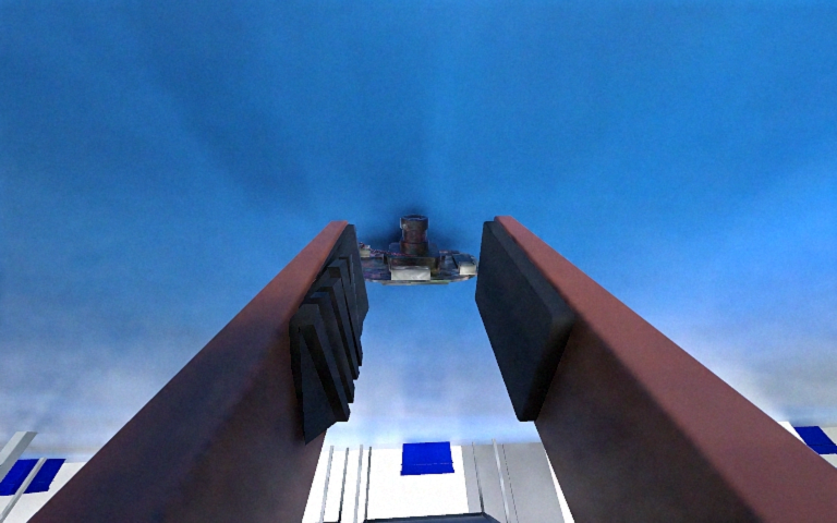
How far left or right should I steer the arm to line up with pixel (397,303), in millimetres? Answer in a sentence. To line the gripper up with pixel (397,303), it needs to move 16 millimetres left.
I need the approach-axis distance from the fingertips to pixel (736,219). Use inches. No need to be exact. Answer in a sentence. For the fingertips to be even with pixel (736,219), the arm must advance 3 inches.
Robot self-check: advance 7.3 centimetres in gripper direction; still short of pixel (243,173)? No.
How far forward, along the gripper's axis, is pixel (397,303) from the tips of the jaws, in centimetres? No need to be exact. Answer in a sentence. In the pointing direction, the distance still to close between the jaws and pixel (397,303) is 10 centimetres.
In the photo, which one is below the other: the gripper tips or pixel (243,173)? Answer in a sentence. The gripper tips appear below pixel (243,173) in the photo.
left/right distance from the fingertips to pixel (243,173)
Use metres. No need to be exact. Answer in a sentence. I need to move sideways to line up with pixel (243,173), and the move is 0.07 metres left.
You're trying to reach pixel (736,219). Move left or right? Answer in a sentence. To center on pixel (736,219), the arm must translate right.
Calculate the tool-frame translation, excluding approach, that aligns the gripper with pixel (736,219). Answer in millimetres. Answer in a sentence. In the gripper's own frame, pointing the fingers straight at pixel (736,219) calls for a shift of 180 millimetres right and 14 millimetres down.
